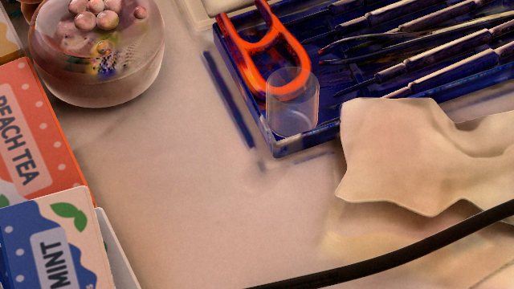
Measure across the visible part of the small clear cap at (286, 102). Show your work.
Actual size ≈ 2.0 cm
Edge pixels: (266, 102), (318, 102)
Apparent size = 318 − 266 = 52 px
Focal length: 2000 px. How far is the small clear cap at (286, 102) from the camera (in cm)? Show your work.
Distance = focal length × actual size ÷ apparent size = 2000 × 2.0 ÷ 52 = 76.9 cm
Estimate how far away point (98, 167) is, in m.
0.756
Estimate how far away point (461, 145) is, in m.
0.752
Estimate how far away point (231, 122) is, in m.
0.768
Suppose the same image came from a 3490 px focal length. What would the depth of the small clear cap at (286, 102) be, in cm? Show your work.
Distance = focal length × actual size ÷ apparent size = 3490 × 2.0 ÷ 52 = 134.2 cm
